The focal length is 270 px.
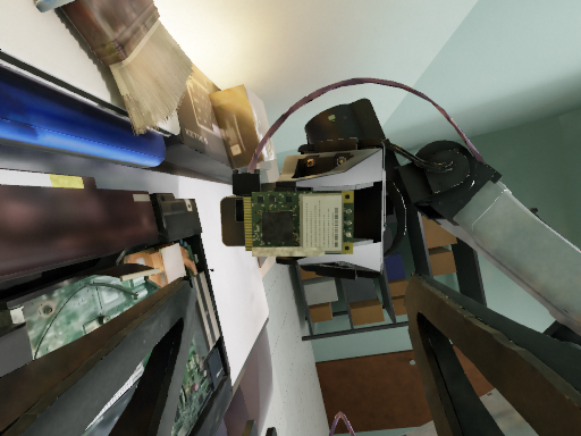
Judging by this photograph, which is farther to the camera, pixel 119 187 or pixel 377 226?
pixel 119 187

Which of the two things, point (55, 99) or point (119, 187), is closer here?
point (55, 99)

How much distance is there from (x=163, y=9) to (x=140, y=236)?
34.0 centimetres

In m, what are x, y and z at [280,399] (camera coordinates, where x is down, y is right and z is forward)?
(1.015, -0.054, 1.517)

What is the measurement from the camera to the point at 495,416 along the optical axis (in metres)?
0.259

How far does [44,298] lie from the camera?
0.146m

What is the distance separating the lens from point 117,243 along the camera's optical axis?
186 mm

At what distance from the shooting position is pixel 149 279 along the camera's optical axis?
22.1cm

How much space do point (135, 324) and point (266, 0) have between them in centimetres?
46.9

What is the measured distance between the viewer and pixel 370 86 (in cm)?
79.8

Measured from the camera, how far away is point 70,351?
0.178 ft

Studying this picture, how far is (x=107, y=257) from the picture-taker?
19.1 centimetres

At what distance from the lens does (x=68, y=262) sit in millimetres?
154

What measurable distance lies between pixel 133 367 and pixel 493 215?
28.9 cm

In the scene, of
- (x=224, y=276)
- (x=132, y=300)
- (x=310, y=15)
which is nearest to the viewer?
(x=132, y=300)

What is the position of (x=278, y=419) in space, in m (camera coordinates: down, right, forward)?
(1.051, -0.062, 1.411)

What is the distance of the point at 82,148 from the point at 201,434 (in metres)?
0.254
